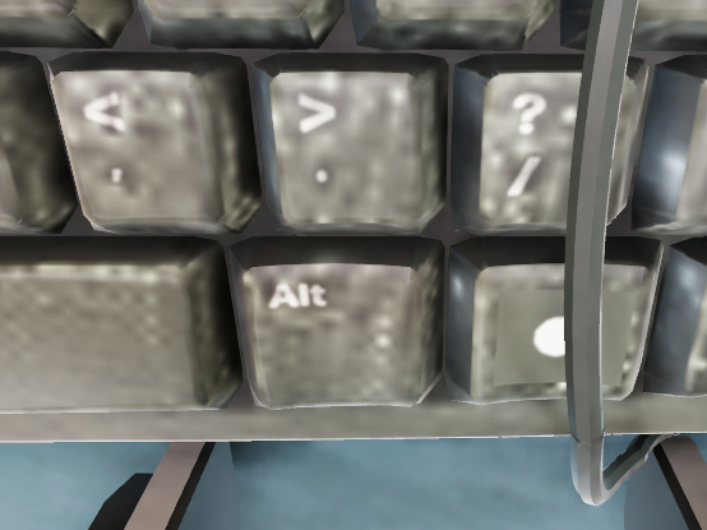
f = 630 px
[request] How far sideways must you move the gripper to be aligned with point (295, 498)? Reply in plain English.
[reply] 23mm left.
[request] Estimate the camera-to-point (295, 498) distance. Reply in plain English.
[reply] It's about 108mm away.
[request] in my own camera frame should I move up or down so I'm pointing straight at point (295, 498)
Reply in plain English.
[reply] Down in the wrist-cam view.
